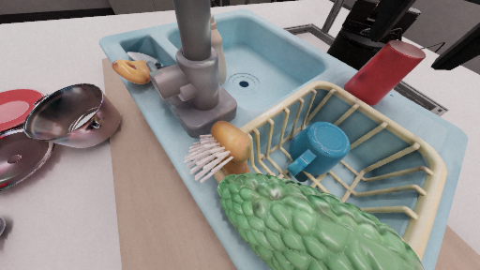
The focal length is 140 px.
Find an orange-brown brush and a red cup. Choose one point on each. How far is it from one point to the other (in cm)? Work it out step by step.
Orange-brown brush: pixel (230, 149), depth ≈ 8.4 cm
Red cup: pixel (388, 69), depth ≈ 13.7 cm
Offset in the image plane ≈ 16.4 cm
Depth offset = 13.7 − 8.4 = 5.3 cm
Straight-line distance = √(offset in the image plane² + depth offset²) = √(16.4² + 5.3²) = 17.2 cm
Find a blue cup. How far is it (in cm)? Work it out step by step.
Position in the image: (330, 142)
Edge pixels: (291, 175), (339, 127)
Size in the image = √((339 − 291)² + (175 − 127)²) = 68 px
Physical size ≈ 7.5 cm
Distance from the camera = focal length × physical size ÷ size in the image = 140 × 7.5 ÷ 68 = 15.4 cm
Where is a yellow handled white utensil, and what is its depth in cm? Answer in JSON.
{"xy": [133, 74], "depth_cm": 13.0}
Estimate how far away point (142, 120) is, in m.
0.260
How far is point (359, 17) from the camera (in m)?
0.279
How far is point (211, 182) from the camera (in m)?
0.107
